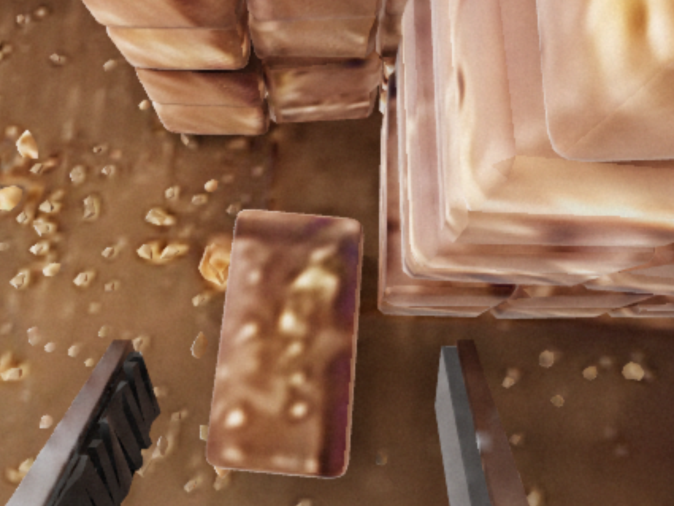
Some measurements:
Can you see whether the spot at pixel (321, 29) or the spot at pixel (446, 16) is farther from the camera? the spot at pixel (321, 29)
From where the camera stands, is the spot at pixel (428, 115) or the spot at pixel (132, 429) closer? the spot at pixel (428, 115)
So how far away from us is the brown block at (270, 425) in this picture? about 109 millimeters
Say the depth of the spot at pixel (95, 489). about 94 millimeters
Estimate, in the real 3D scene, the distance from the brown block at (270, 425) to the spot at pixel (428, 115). about 68 millimeters
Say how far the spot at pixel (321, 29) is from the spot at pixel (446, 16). about 47 millimeters
